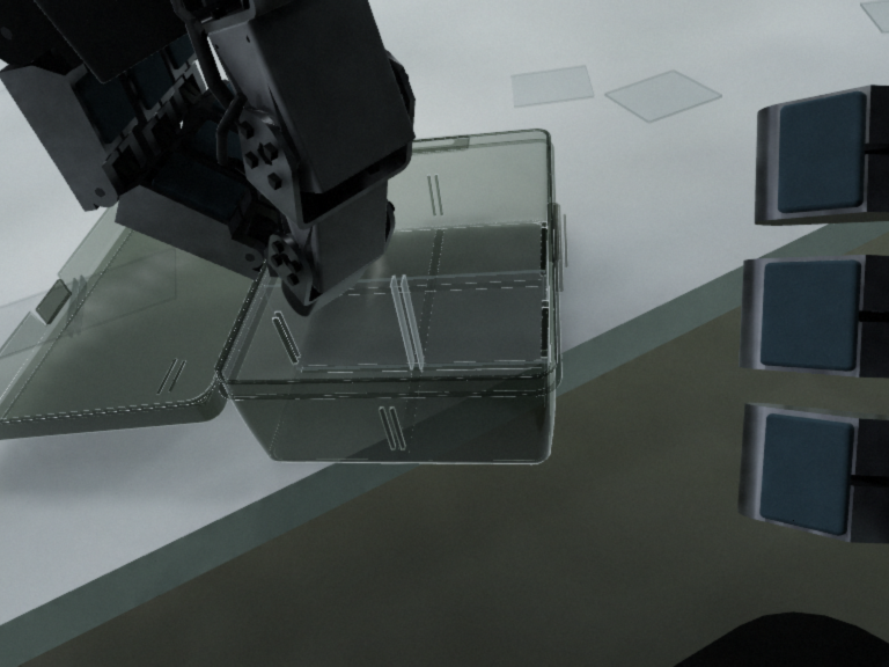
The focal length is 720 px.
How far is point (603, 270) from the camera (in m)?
0.330
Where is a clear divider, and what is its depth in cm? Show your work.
Pixel: (558, 92)
Edge pixels: (512, 91), (590, 81)
Apparent span = √((590 − 512)² + (91 − 81)²) = 79 px
Actual span ≈ 5.0 cm
Distance = focal length × actual span ÷ apparent span = 720 × 5.0 ÷ 79 = 45.6 cm
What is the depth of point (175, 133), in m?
0.300
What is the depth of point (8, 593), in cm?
25.7
